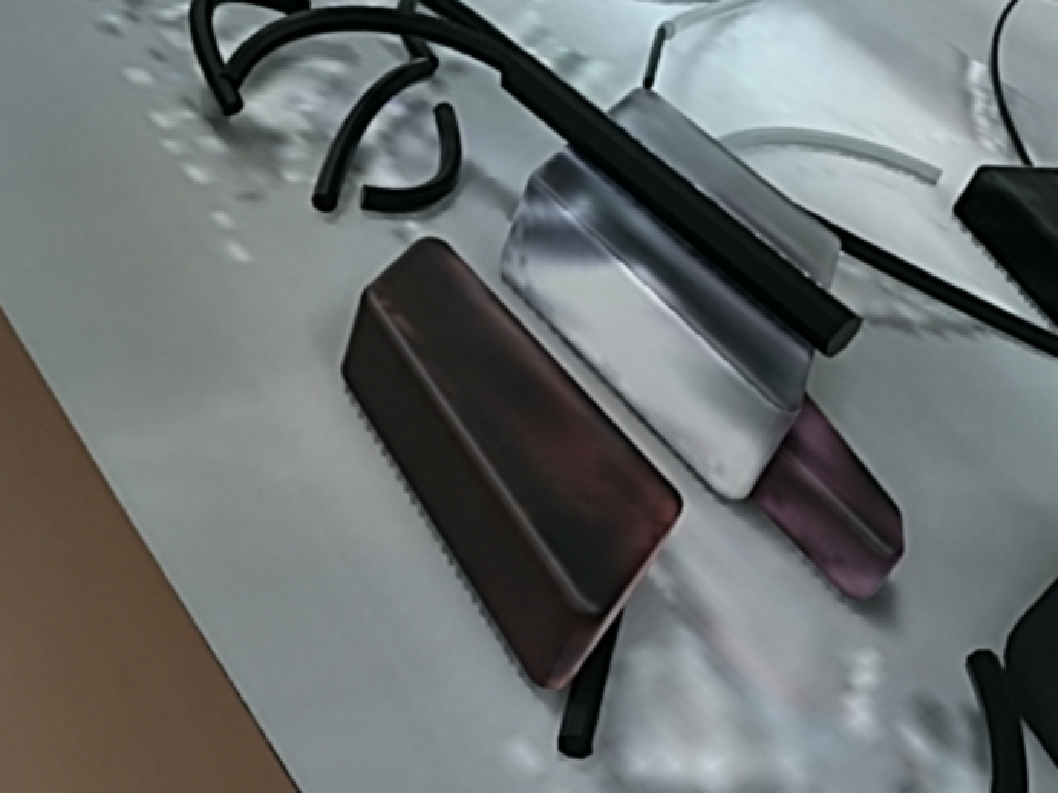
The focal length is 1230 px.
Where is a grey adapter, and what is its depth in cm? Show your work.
Pixel: (732, 358)
Edge pixels: (526, 180), (903, 557)
Size in the image = √((903 - 526)² + (557 - 180)²) = 533 px
True size ≈ 10.5 cm
Depth = focal length · true size / size in the image = 1230 · 10.5 / 533 = 24.2 cm
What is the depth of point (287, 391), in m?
0.219
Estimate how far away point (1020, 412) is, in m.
0.292
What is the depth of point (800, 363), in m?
0.228
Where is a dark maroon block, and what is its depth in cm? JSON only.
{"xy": [556, 553], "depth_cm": 17.9}
